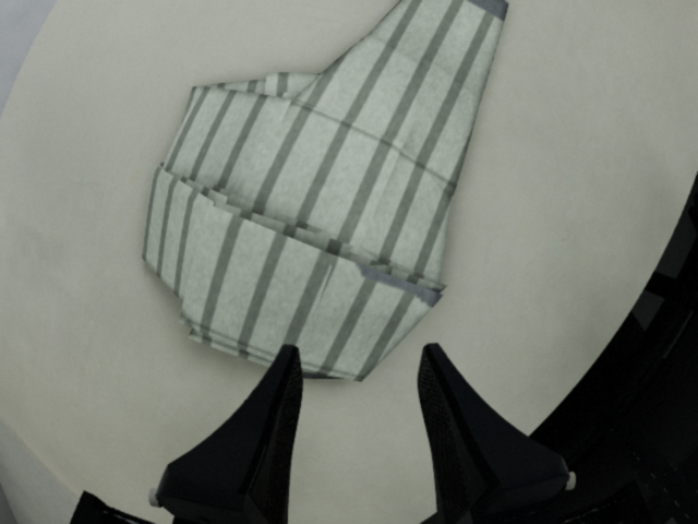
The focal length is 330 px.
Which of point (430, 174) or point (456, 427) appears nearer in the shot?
point (456, 427)

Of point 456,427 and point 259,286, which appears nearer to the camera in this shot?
point 456,427

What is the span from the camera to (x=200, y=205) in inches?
6.60

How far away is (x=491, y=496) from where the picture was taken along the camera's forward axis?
0.054 m

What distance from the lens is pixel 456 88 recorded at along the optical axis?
192mm

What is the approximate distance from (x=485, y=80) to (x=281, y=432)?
0.781 feet

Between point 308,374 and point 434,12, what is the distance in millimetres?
286

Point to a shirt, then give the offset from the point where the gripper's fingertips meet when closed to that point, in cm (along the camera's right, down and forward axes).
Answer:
(275,178), offset (-4.7, -8.7, 5.6)

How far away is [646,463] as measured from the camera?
0.177m

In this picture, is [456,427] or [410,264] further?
[410,264]

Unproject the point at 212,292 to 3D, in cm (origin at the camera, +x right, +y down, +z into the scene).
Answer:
(-8.0, 1.7, 17.8)

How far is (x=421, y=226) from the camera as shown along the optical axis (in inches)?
7.94

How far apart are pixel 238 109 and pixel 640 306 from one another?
1577 mm

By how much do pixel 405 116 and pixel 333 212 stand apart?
0.078m

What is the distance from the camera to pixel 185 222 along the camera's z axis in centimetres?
17.7

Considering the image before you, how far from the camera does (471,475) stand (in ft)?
0.207

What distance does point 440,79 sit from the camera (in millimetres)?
190

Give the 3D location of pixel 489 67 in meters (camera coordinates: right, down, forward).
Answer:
(0.100, -0.139, 0.189)
